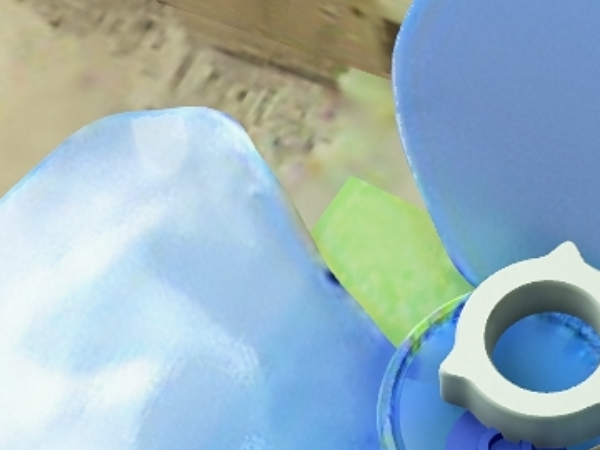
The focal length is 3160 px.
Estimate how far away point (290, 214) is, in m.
0.91
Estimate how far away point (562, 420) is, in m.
0.81
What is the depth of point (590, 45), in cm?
89.7
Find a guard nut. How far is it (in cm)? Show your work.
Position in the image: (584, 289)
Endpoints: (516, 263), (561, 448)
Size in pixels = √((561 − 516)² + (448 − 263)²) = 190 px
Actual size ≈ 5.0 cm
Depth = focal length × actual size ÷ size in pixels = 3160 × 5.0 ÷ 190 = 83.2 cm
